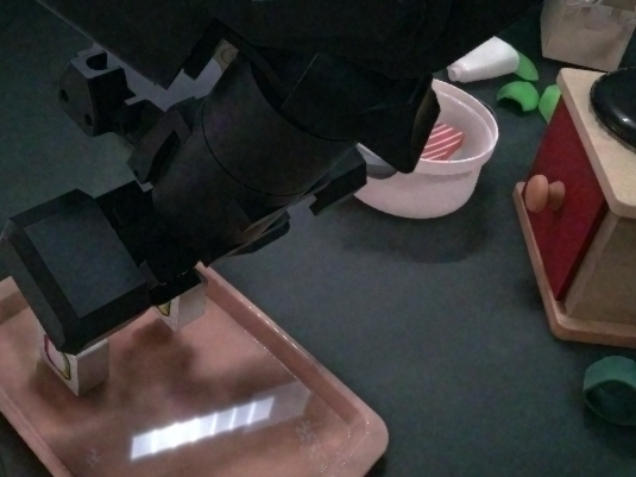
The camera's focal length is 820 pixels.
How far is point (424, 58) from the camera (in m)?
0.255
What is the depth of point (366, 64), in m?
0.267
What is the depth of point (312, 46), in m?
0.255
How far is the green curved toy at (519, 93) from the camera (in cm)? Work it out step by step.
Physical size ≈ 3.3 cm
Opposite edges: (503, 87), (538, 101)
Size in the image = √((538 - 503)² + (101 - 87)²) = 38 px
Distance = focal length · physical size / size in the image = 820 · 3.3 / 38 = 71.2 cm
